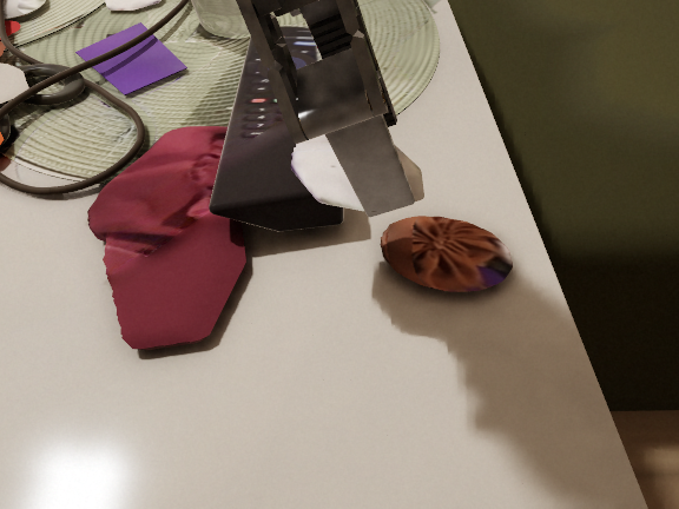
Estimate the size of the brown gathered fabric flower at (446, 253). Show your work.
Physical size: about 7.2 cm
Endpoints: (381, 242), (512, 266)
Apparent size = sqrt((512 - 381)^2 + (266 - 242)^2) = 133 px
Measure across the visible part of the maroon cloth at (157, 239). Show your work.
Physical size: about 7.6 cm
Endpoints: (105, 247), (241, 227)
Apparent size = sqrt((241 - 105)^2 + (247 - 227)^2) = 137 px
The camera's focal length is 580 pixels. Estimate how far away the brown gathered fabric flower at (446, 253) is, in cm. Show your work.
Depth = focal length * physical size / apparent size = 580 * 7.2 / 133 = 31.4 cm
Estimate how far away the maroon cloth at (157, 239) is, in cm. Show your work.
Depth = focal length * physical size / apparent size = 580 * 7.6 / 137 = 32.2 cm
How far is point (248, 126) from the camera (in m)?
0.362
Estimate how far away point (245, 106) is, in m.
0.379
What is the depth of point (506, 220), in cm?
34.2
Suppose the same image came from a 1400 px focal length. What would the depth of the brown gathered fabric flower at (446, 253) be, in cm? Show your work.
Depth = focal length * physical size / apparent size = 1400 * 7.2 / 133 = 75.8 cm
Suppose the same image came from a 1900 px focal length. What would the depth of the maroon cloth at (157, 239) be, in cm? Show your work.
Depth = focal length * physical size / apparent size = 1900 * 7.6 / 137 = 105.4 cm
